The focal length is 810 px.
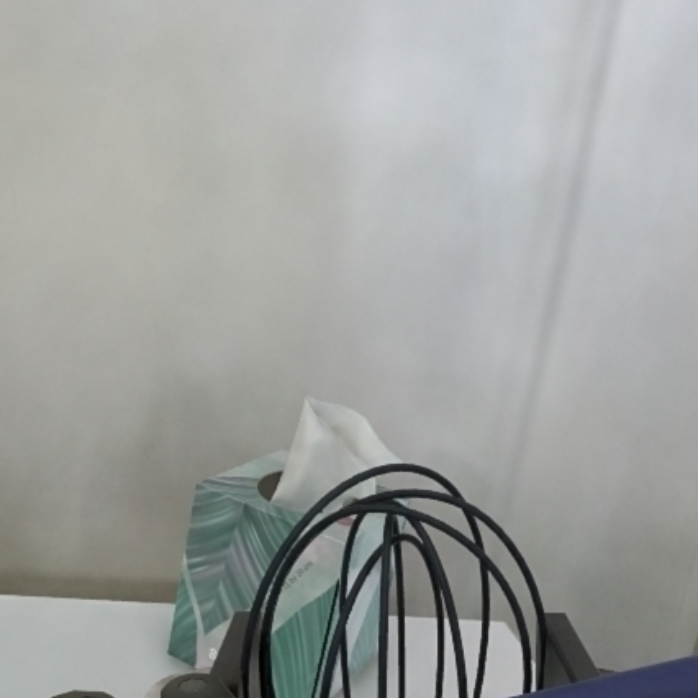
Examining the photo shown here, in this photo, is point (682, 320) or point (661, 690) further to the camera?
point (682, 320)

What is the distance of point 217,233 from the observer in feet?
2.56

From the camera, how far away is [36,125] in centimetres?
72.7

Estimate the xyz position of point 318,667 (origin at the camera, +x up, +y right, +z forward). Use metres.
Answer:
(-0.203, -0.019, 0.511)

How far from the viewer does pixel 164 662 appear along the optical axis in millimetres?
559

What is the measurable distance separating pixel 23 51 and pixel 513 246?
1.611 ft

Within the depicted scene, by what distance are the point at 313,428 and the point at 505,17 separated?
1.586 ft

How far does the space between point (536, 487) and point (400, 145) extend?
1.351 feet

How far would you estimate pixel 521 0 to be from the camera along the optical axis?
0.79 metres

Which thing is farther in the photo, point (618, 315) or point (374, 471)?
point (618, 315)

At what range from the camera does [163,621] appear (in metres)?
0.61

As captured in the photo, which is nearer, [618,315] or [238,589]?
[238,589]

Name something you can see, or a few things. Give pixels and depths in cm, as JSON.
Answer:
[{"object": "black whisk", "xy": [430, 551], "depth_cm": 16.7}]

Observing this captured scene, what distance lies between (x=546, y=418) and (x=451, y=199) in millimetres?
270

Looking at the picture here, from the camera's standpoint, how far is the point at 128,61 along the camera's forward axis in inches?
28.79

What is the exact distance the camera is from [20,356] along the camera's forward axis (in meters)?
0.77

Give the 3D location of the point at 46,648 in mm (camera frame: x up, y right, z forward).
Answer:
(-203, -204, 551)

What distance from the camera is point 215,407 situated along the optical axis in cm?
81.9
